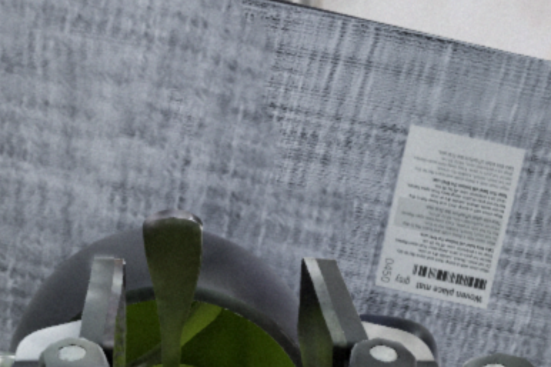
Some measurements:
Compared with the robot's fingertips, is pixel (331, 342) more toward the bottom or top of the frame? bottom
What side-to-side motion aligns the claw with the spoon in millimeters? left by 9 mm
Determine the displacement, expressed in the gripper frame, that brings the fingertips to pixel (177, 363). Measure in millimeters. left by 7 mm, down by 50 mm, forward by 44 mm
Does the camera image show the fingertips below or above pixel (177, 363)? above
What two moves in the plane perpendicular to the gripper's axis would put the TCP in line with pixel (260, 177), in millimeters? right by 26 mm, down by 26 mm
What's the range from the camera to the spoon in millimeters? roughly 215 mm
